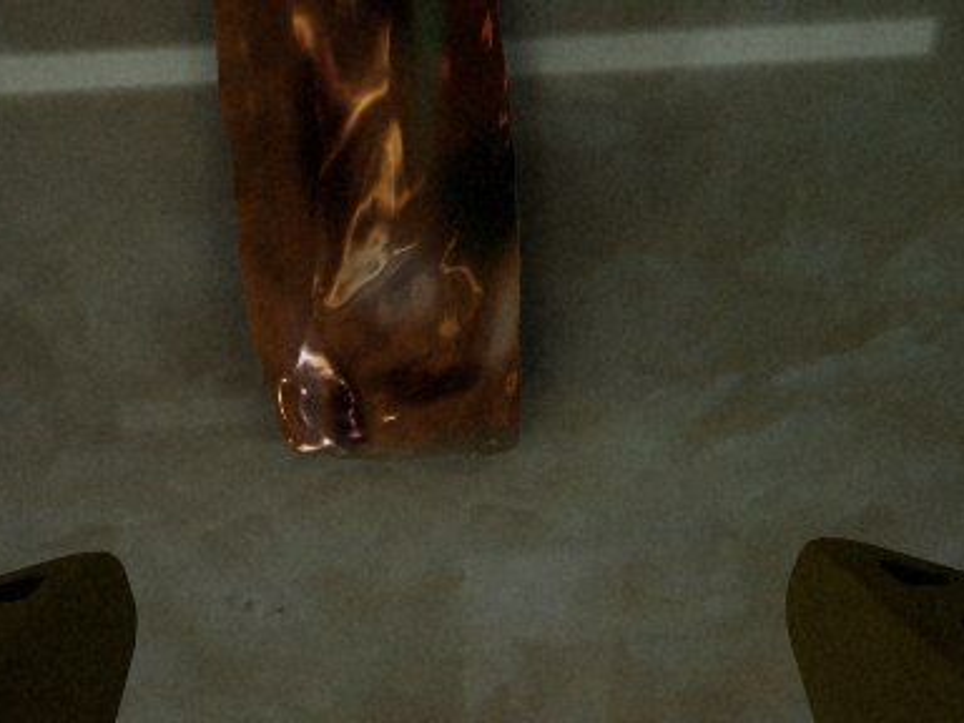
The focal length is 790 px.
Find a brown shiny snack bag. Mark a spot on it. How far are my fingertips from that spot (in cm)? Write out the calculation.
Where the fingertips would meet: at (468, 604), depth: about 9.4 cm
Brown shiny snack bag: at (390, 121), depth: about 13.1 cm
Ahead = object depth - fingertip depth = 13.1 - 9.4 = 3.7 cm
Right of the fingertips: about -1.3 cm
Down from the fingertips: about -6.9 cm
Straight-line distance = sqrt(ahead^2 + right^2 + down^2) = sqrt(3.7^2 + (-1.3)^2 + (-6.9)^2) = 7.9 cm
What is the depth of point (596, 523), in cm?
20.7
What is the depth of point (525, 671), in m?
0.230
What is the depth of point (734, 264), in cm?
17.7
